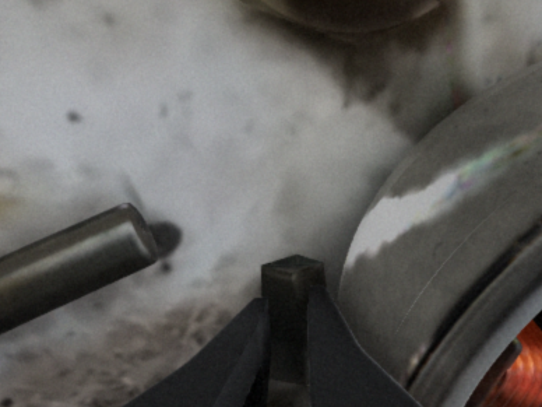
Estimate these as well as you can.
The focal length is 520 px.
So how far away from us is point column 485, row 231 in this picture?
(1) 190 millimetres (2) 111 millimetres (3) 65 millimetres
3
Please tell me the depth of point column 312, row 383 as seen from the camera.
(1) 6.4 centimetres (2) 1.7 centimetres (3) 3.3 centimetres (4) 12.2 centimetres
1
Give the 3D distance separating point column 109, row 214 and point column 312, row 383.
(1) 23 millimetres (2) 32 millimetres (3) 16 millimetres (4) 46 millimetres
4
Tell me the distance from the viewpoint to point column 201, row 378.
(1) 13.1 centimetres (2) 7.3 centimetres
2
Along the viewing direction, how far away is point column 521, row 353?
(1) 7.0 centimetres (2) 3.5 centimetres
1
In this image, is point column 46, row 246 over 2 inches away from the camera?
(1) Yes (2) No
1
